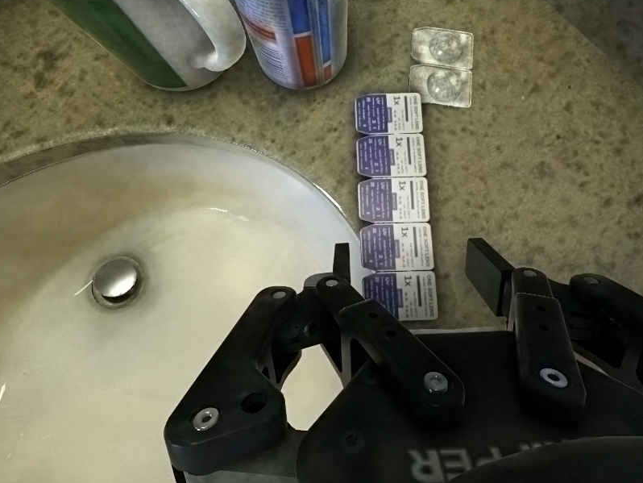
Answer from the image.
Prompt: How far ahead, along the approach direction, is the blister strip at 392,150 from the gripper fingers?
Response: Looks like 0.055 m.

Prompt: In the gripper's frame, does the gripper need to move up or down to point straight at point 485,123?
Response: Go up.

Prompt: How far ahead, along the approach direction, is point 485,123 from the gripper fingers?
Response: Looks like 0.074 m.

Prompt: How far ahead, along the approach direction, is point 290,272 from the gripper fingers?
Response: Looks like 0.129 m.

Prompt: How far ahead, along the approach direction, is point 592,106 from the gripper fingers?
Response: Looks like 0.081 m.

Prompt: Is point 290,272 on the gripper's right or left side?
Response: For point 290,272, it's left.

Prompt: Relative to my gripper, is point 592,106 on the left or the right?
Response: Right.

